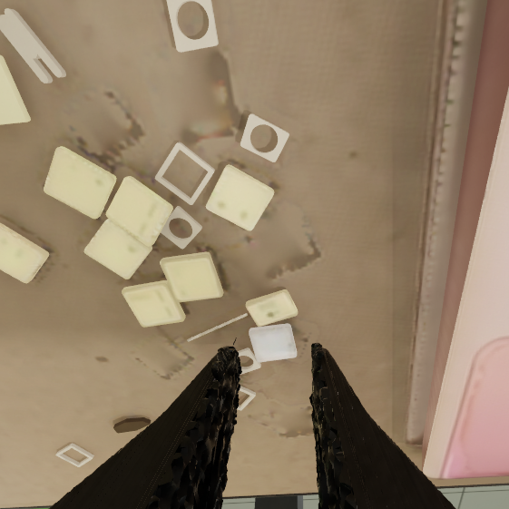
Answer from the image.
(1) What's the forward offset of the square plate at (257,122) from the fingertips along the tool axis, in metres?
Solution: 0.009
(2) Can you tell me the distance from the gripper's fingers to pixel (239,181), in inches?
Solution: 2.2
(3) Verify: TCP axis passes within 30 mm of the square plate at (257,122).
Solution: no
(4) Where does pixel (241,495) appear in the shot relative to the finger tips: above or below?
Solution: below
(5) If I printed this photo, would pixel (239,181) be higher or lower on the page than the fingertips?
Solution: higher
